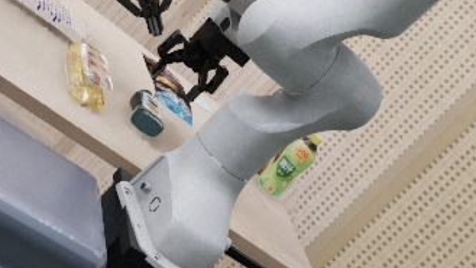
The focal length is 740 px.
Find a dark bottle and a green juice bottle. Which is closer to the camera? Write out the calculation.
Dark bottle: pixel (151, 123), depth ~ 140.3 cm
Green juice bottle: pixel (300, 158), depth ~ 169.9 cm
Comparison: 140.3 < 169.9
Closer to the camera: dark bottle
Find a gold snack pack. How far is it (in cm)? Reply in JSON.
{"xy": [91, 91], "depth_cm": 129.6}
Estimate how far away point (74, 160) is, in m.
2.65
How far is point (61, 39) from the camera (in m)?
1.49
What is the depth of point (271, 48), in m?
1.02
